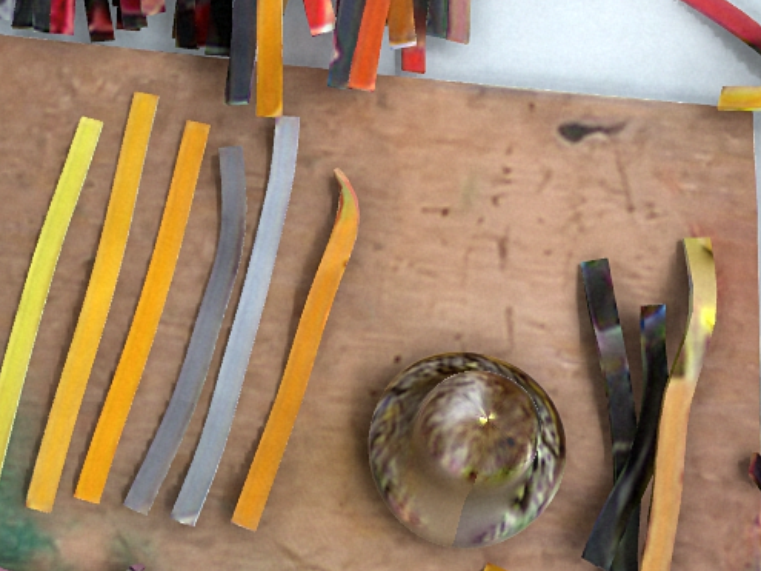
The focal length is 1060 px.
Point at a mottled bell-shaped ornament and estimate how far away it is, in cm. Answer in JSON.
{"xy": [489, 444], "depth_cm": 30.8}
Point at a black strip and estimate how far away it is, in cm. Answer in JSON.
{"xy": [612, 531], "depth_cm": 33.4}
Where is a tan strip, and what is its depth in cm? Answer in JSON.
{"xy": [694, 350], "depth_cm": 34.6}
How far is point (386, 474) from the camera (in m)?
0.336
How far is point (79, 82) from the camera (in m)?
0.391
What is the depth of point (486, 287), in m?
0.367
